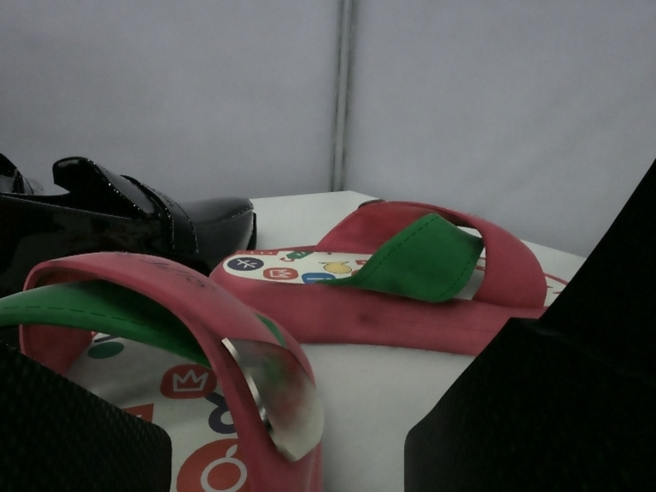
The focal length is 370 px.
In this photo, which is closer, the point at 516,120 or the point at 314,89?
the point at 516,120

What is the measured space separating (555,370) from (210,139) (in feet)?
2.144

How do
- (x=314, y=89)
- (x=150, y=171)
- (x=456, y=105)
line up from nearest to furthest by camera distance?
(x=456, y=105) < (x=150, y=171) < (x=314, y=89)

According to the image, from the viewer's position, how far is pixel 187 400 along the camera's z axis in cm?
13.8

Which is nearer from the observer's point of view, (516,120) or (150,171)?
(516,120)

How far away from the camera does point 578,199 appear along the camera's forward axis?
16.86 inches

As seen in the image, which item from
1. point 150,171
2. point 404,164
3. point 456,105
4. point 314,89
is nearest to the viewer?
point 456,105

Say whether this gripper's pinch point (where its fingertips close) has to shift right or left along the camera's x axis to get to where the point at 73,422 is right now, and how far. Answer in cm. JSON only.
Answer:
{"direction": "left", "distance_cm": 2.5}

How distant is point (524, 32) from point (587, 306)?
1.781 ft

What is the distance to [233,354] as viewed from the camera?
84mm

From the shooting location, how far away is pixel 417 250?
207 millimetres

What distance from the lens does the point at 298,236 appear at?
445 millimetres

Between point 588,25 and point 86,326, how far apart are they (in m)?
0.521

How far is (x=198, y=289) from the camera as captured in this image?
4.36 inches

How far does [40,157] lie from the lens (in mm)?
496

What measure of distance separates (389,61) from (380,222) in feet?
1.450

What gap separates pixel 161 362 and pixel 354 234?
0.180 m

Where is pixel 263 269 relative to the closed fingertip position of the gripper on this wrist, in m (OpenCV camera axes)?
(-0.035, -0.022, 0.173)

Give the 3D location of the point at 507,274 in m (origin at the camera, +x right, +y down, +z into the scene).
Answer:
(0.104, 0.016, 0.214)

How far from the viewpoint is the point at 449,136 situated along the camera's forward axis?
0.554m

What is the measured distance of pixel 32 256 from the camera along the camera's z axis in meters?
0.183

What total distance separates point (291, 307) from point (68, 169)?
0.182 meters

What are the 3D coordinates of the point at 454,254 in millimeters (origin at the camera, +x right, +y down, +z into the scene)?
(71, 5, 207)

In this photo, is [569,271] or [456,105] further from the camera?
[456,105]

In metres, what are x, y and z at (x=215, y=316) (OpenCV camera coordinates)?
(-0.029, 0.018, 0.096)

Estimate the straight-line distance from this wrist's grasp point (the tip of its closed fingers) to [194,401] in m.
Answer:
0.076

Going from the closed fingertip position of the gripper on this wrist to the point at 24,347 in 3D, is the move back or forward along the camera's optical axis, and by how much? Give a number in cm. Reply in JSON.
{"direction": "forward", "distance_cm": 4.7}
